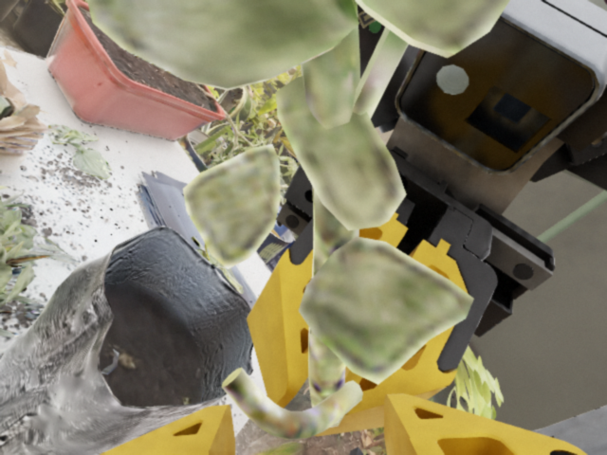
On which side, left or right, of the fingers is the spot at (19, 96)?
Going by the photo, left.

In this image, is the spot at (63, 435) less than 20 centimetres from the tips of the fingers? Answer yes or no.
yes

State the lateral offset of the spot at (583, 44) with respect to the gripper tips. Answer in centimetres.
It's 6.1 centimetres to the right.

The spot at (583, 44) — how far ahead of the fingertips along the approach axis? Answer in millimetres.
23 millimetres or so.

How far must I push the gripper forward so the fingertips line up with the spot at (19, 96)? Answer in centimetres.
Still 27.8 centimetres.

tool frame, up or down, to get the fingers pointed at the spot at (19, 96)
The gripper should go up.

